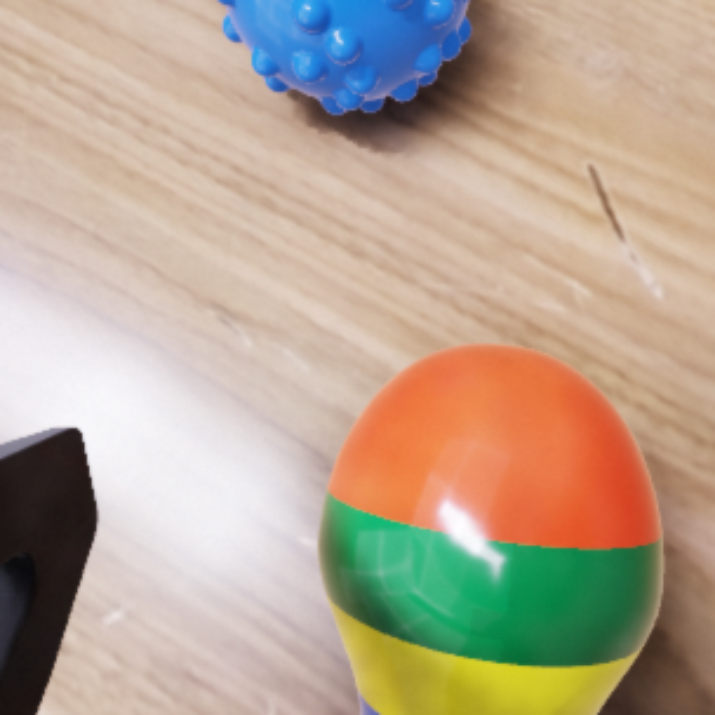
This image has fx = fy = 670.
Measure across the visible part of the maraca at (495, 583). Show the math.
True size ≈ 5.3 cm
Edges: (322, 583), (662, 583)
Size in the image = 662 - 322 = 340 px
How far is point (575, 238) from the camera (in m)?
0.168
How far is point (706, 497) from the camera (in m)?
0.154
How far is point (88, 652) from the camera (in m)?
0.146
